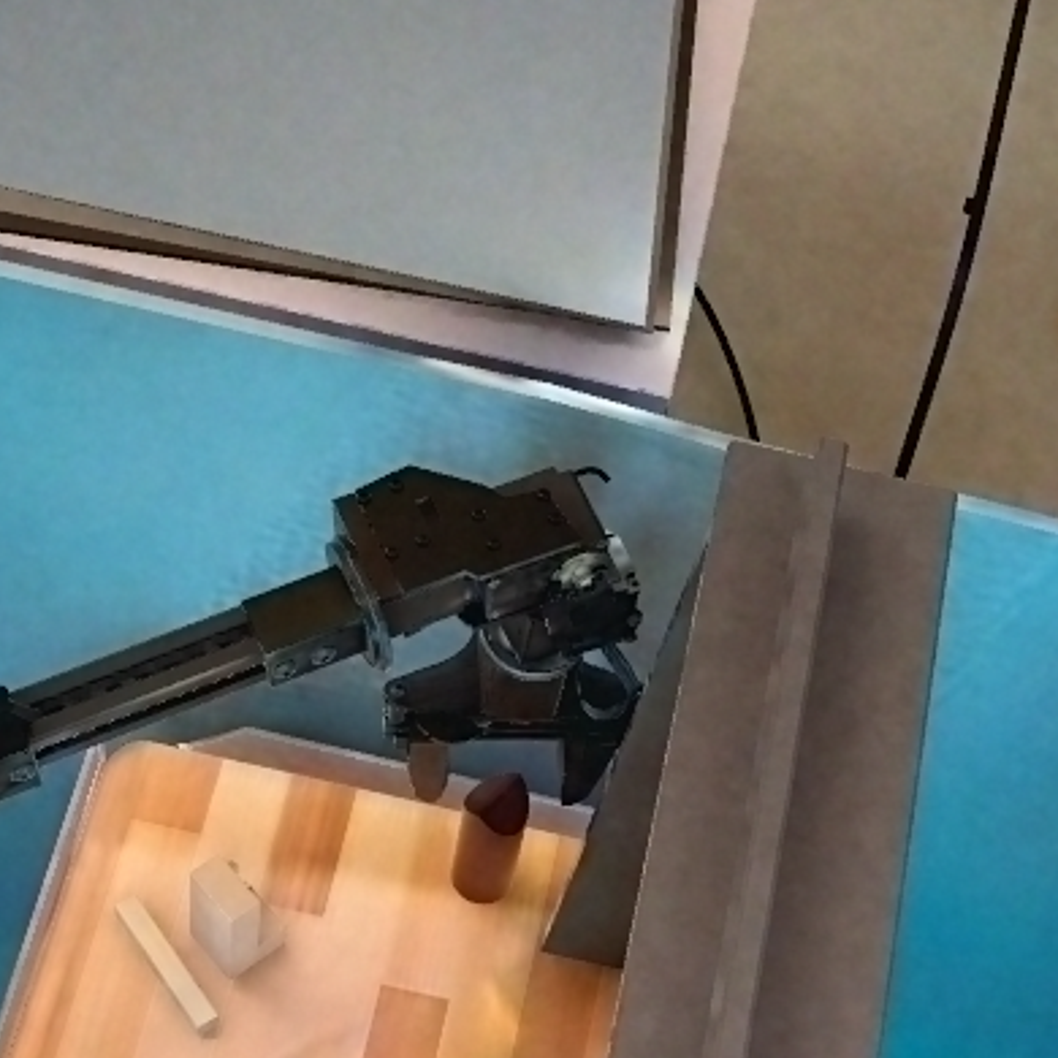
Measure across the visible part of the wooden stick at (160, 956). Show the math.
Real size ≈ 6.7 cm
Endpoints: (123, 900), (208, 1027)
Size in the image = √((208 − 123)² + (1027 − 900)²) = 153 px
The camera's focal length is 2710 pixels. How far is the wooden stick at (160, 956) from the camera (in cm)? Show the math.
Distance = focal length × real size / size in the image = 2710 × 6.7 / 153 = 118.7 cm
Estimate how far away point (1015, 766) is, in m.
1.20
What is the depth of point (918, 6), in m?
2.25
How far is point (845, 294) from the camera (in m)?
2.07
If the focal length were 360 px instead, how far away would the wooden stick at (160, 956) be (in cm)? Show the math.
Distance = focal length × real size / size in the image = 360 × 6.7 / 153 = 15.8 cm
